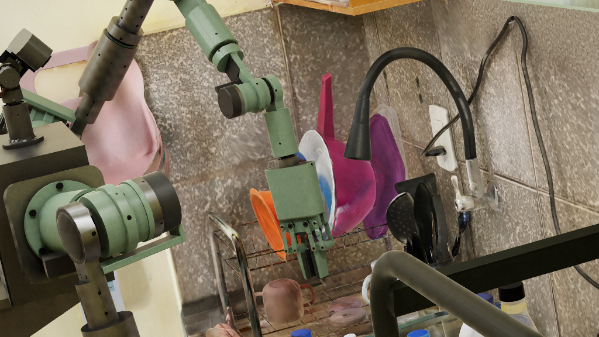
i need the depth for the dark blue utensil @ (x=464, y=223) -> about 2.61 metres
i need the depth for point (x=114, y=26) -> about 2.53 metres
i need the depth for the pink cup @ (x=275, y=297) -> about 2.81 metres
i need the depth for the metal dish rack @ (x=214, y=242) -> about 2.84 metres
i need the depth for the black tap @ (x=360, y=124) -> about 2.40 metres
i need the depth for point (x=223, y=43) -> about 2.44 metres
